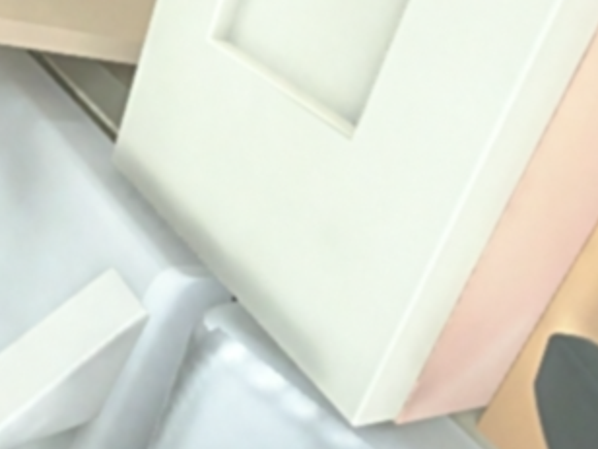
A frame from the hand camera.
Prompt: Estimate depth: pixel (x=331, y=109). (Unit: m)
Response: ~0.229 metres

Prompt: Which is the more distant of pixel (x=212, y=84) and pixel (x=117, y=193)?
Response: Pixel (x=117, y=193)

Prompt: Check which of pixel (x=117, y=57) and pixel (x=389, y=92) is farther from the camera.
Response: Pixel (x=117, y=57)

Prompt: From this vantage point, how far off is pixel (x=70, y=241) in m?
Response: ~0.308 metres

